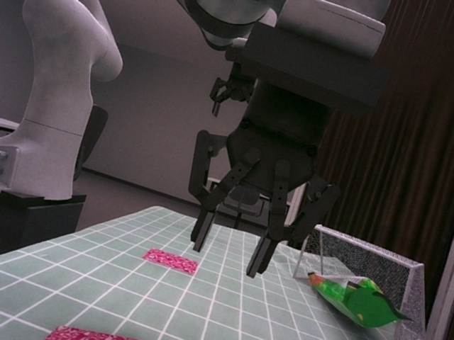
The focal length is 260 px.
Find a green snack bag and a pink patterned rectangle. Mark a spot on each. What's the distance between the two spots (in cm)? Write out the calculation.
Green snack bag: pixel (372, 301), depth ≈ 36.0 cm
Pink patterned rectangle: pixel (181, 261), depth ≈ 43.7 cm
Offset across the image ≈ 28.2 cm
Depth offset = 43.7 − 36.0 = 7.7 cm
Total distance = √(offset across the image² + depth offset²) = √(28.2² + 7.7²) = 29.2 cm
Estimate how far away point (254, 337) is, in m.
0.290
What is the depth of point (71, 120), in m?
0.527
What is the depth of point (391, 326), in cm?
44.3
